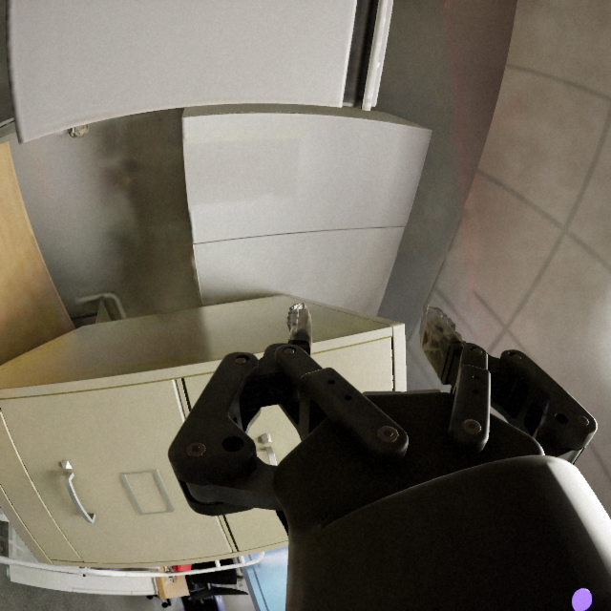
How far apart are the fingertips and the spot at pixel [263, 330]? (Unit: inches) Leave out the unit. 14.3
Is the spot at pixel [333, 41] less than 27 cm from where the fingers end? Yep.
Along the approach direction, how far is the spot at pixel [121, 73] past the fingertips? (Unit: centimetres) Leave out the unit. 2.8
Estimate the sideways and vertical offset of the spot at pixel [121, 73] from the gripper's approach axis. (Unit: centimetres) left by 16.5; up by 17.3
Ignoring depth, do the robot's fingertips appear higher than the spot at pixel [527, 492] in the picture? Yep.
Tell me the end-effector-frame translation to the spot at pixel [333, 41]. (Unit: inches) left by 0.6; up by 7.8; forward by 2.9
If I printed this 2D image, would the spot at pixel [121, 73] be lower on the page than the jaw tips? Nope.
